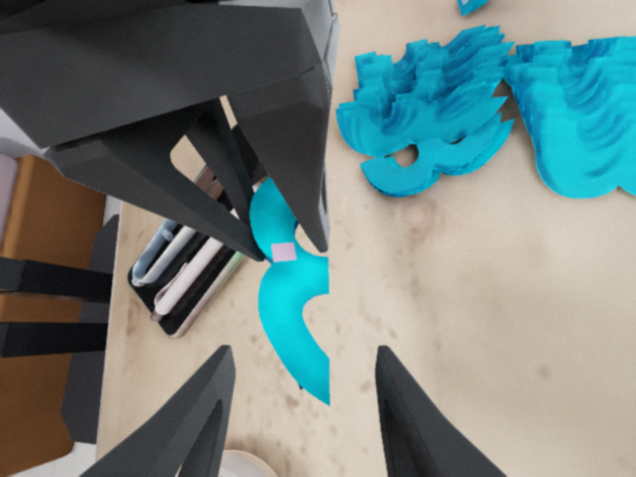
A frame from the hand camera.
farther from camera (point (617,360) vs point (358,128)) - Point (358,128).
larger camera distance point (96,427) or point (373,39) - Point (96,427).
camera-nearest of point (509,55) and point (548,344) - Point (548,344).
